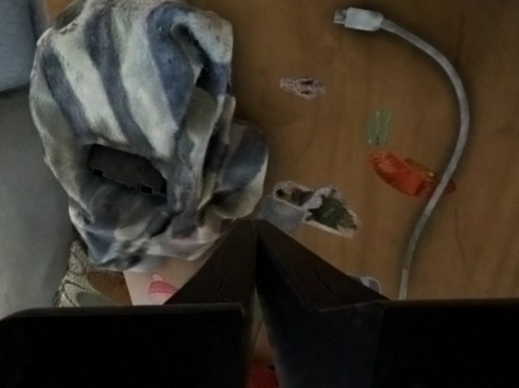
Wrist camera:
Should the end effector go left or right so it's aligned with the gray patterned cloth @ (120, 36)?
left
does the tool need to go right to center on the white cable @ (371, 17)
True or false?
true
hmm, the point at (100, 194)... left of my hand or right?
left
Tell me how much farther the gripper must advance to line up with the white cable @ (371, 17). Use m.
0.092 m
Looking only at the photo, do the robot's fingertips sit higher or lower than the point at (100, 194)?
lower
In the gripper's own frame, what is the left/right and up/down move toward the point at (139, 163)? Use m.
left by 0.064 m; down by 0.016 m
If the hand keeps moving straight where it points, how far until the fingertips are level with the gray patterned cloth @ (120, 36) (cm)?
10.5 cm
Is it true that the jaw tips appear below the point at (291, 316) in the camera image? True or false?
false
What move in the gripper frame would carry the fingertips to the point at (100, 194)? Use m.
left by 0.094 m; down by 0.039 m; forward by 0.125 m
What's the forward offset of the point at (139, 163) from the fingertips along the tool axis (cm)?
12.4 cm
